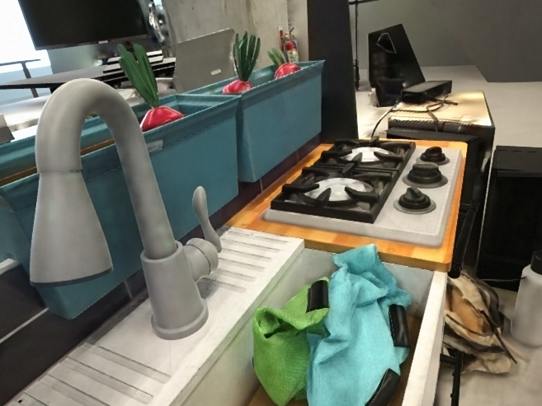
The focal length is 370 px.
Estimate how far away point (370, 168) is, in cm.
55.8
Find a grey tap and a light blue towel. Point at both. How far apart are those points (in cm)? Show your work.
Grey tap: at (76, 245), depth ≈ 18.6 cm
Light blue towel: at (365, 293), depth ≈ 40.1 cm
Offset across the image ≈ 20.2 cm
Depth offset = 40.1 - 18.6 = 21.5 cm
Distance = sqrt(offset across the image^2 + depth offset^2) = sqrt(20.2^2 + 21.5^2) = 29.5 cm
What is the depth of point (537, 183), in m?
0.995
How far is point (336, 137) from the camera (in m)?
0.750
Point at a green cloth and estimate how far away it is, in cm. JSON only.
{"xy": [280, 381], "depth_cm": 32.2}
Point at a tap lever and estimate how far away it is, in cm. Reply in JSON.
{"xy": [209, 250], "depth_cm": 34.1}
